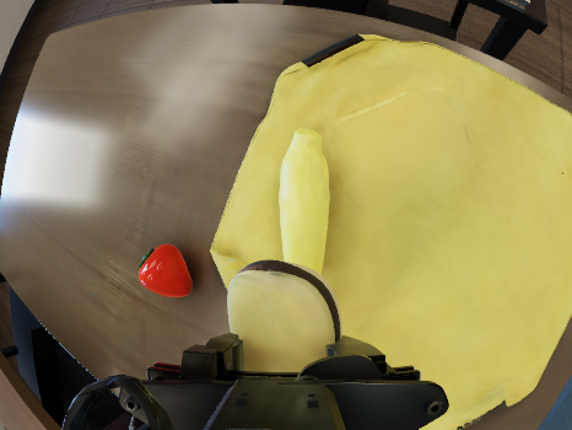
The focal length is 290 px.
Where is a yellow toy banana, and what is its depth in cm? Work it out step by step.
Pixel: (302, 232)
Opposite edges: (278, 198), (328, 201)
Apparent size = sqrt((328 - 278)**2 + (201 - 198)**2) = 50 px
Physical size ~ 3.1 cm
Depth = focal length * physical size / apparent size = 290 * 3.1 / 50 = 18.0 cm
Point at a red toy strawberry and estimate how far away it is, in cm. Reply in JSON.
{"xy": [156, 264], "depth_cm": 19.4}
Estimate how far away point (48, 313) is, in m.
0.297
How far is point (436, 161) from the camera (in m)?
0.180
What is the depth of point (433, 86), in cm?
17.6
